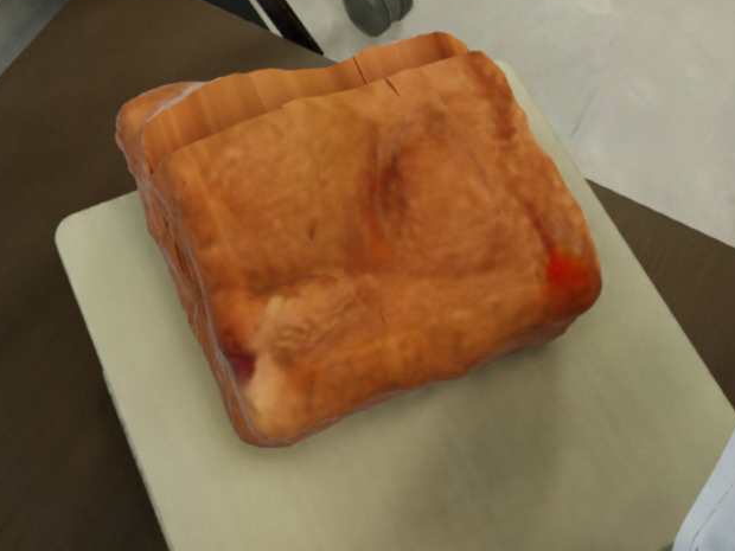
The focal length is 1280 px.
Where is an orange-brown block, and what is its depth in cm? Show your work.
Location: (352, 296)
Endpoints: (175, 285), (539, 143)
Size in pixels = √((539 − 175)² + (285 − 143)²) = 391 px
Actual size ≈ 9.8 cm
Distance = focal length × actual size ÷ size in pixels = 1280 × 9.8 ÷ 391 = 32.1 cm
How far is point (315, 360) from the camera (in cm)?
29.8
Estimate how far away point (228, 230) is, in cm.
29.8
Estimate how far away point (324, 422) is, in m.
0.31
